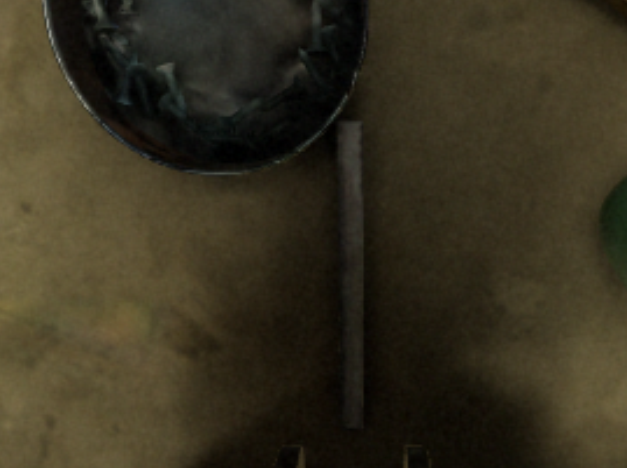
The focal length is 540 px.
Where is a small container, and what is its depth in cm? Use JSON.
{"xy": [203, 31], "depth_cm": 15.8}
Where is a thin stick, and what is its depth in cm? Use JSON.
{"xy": [355, 422], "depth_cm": 20.7}
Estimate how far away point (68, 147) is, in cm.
18.4
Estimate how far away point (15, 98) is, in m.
0.18
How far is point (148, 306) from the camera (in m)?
0.20
